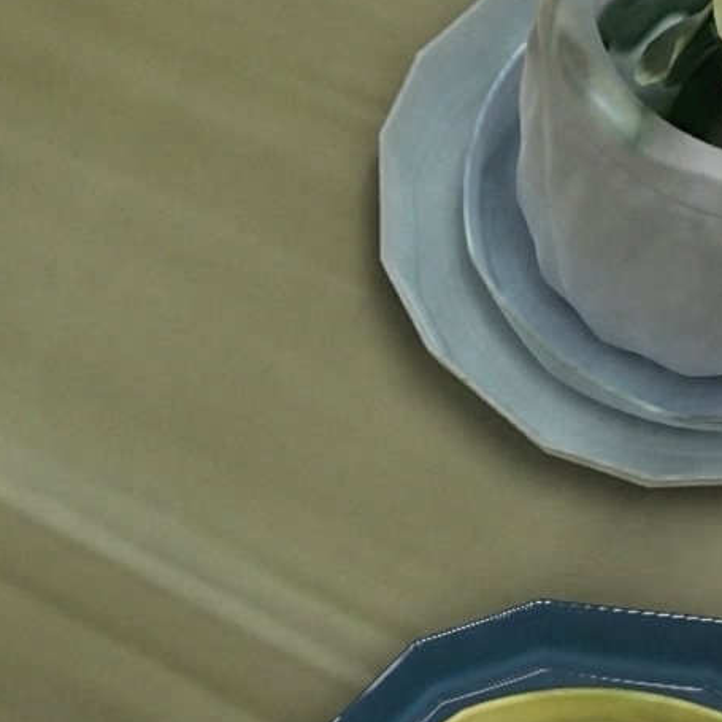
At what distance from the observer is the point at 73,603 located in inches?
12.70

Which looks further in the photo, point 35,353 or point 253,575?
point 35,353

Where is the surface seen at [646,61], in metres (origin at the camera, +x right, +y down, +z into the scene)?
(0.048, -0.050, 0.260)

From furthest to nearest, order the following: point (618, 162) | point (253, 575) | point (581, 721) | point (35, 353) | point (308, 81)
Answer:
point (308, 81)
point (35, 353)
point (253, 575)
point (581, 721)
point (618, 162)

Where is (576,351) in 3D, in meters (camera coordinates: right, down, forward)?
(0.047, -0.002, 0.336)

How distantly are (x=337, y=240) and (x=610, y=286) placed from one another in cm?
7.4

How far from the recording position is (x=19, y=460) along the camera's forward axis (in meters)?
0.337

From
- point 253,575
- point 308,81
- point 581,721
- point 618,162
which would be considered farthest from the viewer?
point 308,81

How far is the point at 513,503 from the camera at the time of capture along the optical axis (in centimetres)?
32.8

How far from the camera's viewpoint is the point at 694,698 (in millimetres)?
307

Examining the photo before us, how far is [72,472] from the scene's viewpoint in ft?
1.100

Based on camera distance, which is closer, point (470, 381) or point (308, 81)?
point (470, 381)

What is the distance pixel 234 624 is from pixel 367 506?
0.038 meters

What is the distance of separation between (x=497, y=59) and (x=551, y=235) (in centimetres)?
6.9

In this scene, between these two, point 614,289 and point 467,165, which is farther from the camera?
point 467,165

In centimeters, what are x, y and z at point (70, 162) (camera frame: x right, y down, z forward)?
(-7.0, -4.8, 36.9)

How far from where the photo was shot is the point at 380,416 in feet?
1.107

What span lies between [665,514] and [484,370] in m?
0.049

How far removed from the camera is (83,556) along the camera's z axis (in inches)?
12.87

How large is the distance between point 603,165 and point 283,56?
126mm

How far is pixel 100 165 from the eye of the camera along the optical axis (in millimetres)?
368

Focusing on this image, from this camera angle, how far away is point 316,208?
36.0cm

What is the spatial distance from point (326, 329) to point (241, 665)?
0.078 metres
